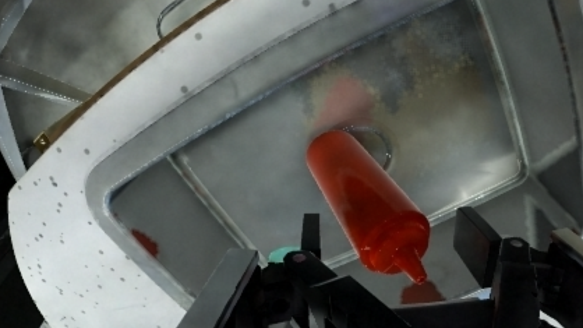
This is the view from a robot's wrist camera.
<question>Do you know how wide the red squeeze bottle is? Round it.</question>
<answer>3 centimeters.</answer>
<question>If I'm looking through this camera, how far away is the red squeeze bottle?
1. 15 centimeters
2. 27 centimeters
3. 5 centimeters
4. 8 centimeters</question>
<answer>1. 15 centimeters</answer>
